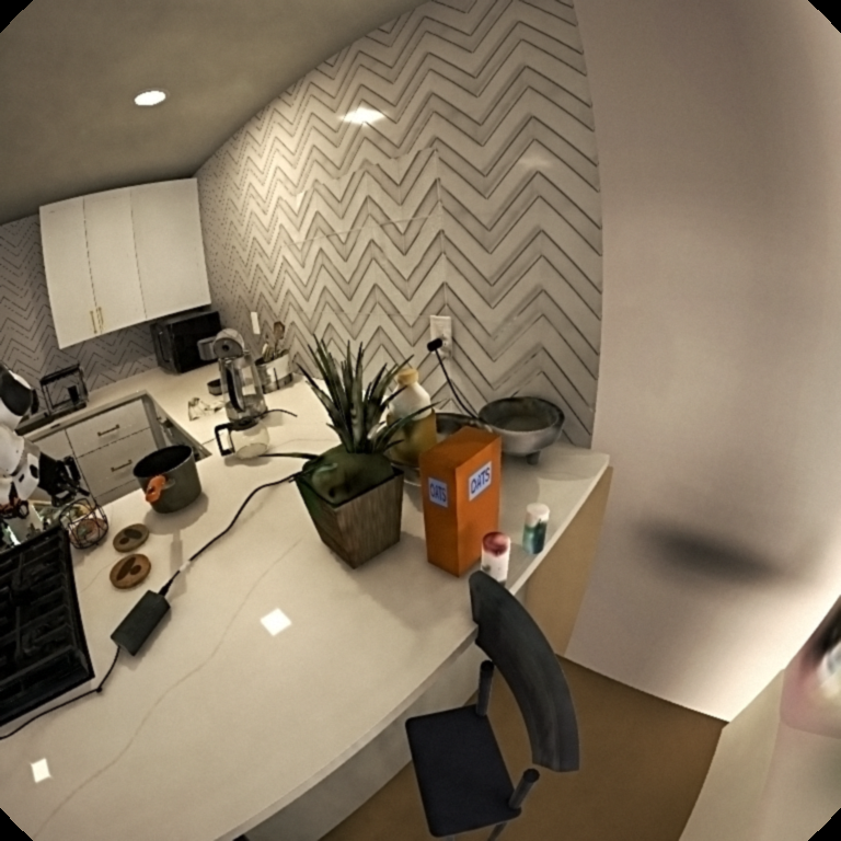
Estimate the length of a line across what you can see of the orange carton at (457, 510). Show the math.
Real size ≈ 24.2 cm
Edges: (456, 577), (460, 429)
Apparent size = √((460 − 456)² + (577 − 429)²) = 148 px
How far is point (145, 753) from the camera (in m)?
0.289
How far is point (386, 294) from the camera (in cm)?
125.7
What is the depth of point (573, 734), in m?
0.297
